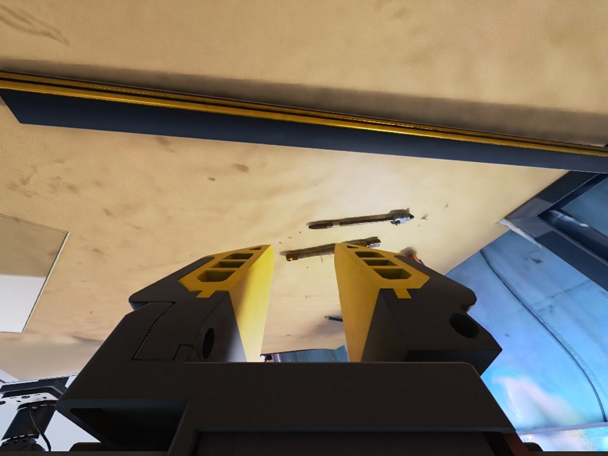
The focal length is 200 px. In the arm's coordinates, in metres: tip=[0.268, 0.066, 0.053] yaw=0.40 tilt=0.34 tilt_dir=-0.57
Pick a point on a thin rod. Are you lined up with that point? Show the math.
Thin rod: pixel (328, 252)
Going straight down, the gripper lands at: (281, 163)
Gap right in the picture ~ 0.057 m
Gap up in the picture ~ -0.140 m
Picture right, in the arm's axes = (cos(yaw), sin(yaw)) = (cos(0.40), sin(0.40)) = (0.921, 0.389)
Picture up, in the arm's axes = (-sin(yaw), cos(yaw)) = (-0.389, 0.921)
Move = gap right * picture right + gap up * picture up = 0.057 * (0.921, 0.389) + (-0.140) * (-0.389, 0.921) = (0.107, -0.107) m
New position = tip + move = (0.268, 0.066) + (0.107, -0.107) = (0.375, -0.041) m
Length of the move = sqrt(0.107**2 + (-0.107)**2) = 0.151 m
Lined up (within 0.02 m)? 0.151 >= 0.02, so no
